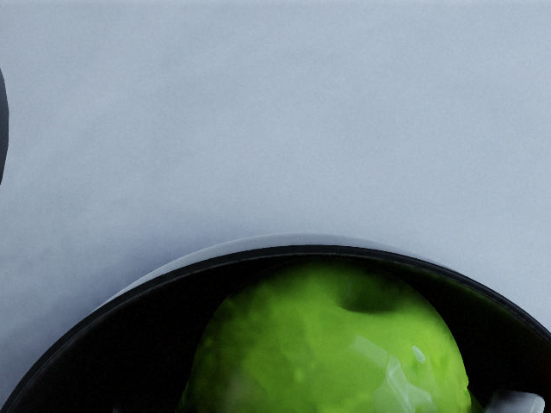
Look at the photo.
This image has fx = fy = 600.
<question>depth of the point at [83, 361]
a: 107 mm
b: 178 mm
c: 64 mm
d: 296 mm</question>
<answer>b: 178 mm</answer>
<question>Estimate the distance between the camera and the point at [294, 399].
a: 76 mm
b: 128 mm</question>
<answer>b: 128 mm</answer>
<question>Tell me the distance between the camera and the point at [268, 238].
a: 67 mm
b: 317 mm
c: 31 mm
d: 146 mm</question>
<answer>d: 146 mm</answer>
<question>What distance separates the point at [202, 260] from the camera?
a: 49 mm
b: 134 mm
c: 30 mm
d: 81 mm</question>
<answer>b: 134 mm</answer>
